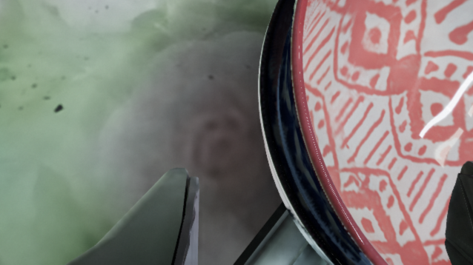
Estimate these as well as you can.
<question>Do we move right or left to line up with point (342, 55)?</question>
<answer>right</answer>
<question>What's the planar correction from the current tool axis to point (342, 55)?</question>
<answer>2.2 cm to the right, 1.4 cm down</answer>
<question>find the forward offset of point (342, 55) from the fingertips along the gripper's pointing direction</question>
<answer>9.5 cm</answer>
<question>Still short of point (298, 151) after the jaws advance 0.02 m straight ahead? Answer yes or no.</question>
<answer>yes</answer>
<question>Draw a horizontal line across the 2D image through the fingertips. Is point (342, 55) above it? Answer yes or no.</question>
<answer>yes</answer>
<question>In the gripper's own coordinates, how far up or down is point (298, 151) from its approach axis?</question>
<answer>1.5 cm down</answer>
